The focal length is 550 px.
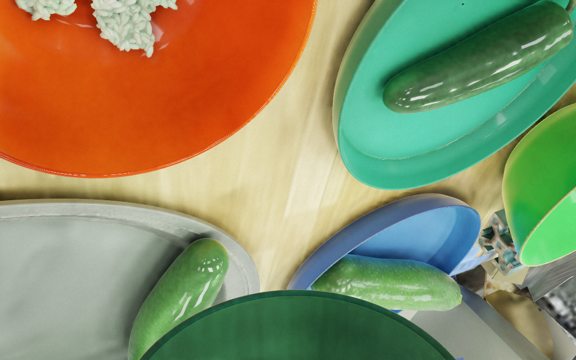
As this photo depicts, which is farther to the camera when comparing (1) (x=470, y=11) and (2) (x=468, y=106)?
(2) (x=468, y=106)

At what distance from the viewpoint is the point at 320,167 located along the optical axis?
33.4cm

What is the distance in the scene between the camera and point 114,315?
1.139 feet

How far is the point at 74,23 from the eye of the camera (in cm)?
19.4

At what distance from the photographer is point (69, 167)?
0.578 feet

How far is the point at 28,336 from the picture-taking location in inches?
12.68

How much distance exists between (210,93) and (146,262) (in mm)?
153

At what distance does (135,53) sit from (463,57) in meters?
0.17

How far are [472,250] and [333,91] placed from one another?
1.131ft

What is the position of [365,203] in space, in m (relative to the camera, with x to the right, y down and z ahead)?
(0.055, 0.017, 0.393)

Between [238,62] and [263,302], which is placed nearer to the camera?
[263,302]

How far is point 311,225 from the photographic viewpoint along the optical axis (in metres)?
0.38

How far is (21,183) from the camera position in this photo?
24.0cm

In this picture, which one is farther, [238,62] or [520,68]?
[520,68]

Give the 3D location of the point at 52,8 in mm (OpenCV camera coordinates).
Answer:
(-77, -56, 182)

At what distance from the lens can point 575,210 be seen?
485mm

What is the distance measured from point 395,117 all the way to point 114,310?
207 mm

